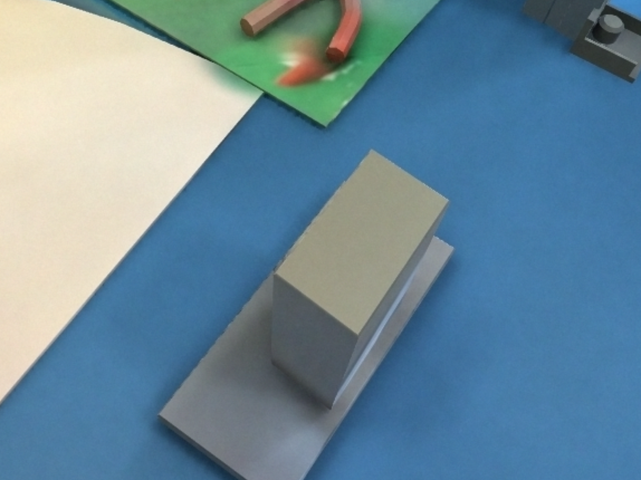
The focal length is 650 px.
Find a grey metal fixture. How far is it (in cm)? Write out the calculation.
Position in the image: (258, 416)
Opposite edges: (263, 280), (378, 365)
Size in the image = √((378 - 263)² + (365 - 280)²) = 143 px
Real size ≈ 6.4 cm
Depth = focal length × real size / size in the image = 650 × 6.4 / 143 = 29.1 cm
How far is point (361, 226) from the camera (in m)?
0.21
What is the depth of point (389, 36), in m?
0.38
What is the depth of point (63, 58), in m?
0.36
